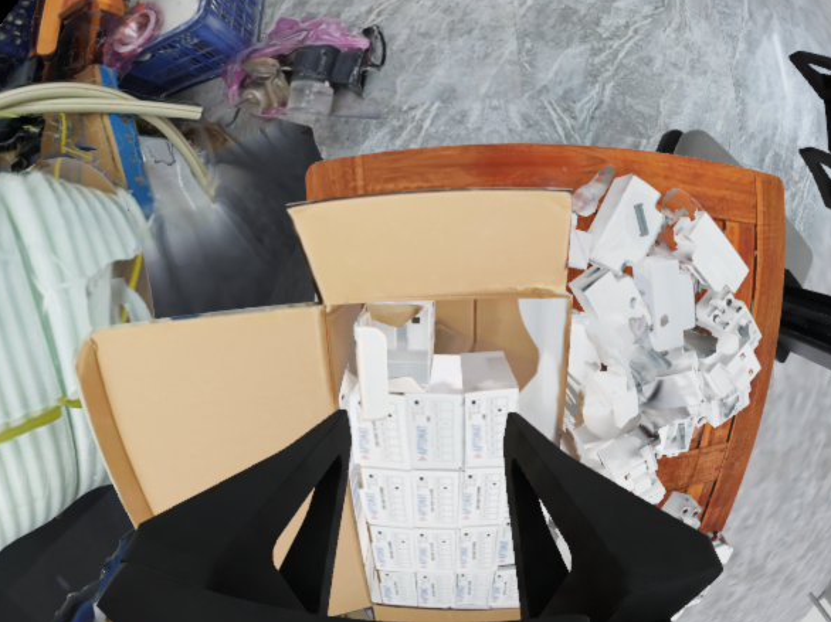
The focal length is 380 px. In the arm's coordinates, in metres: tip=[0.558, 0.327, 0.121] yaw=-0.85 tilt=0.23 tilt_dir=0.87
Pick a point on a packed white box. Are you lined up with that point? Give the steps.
Packed white box: at (504, 597)
Spot straight below the gripper: (440, 314)
Error right in the image ~ 0.065 m
Error up in the image ~ -0.240 m
Image right, in the arm's axes = (cos(yaw), sin(yaw)) = (cos(-0.85), sin(-0.85)) = (0.660, -0.751)
Image up, in the arm's axes = (-sin(yaw), cos(yaw)) = (0.751, 0.660)
Move = error right * image right + error up * image up = 0.065 * (0.660, -0.751) + (-0.240) * (0.751, 0.660) = (-0.137, -0.207) m
Target = tip + move = (0.558, 0.327) + (-0.137, -0.207) = (0.421, 0.120) m
Length of the move = sqrt((-0.137)**2 + (-0.207)**2) = 0.248 m
Lined up (within 0.02 m)? 0.248 >= 0.02, so no
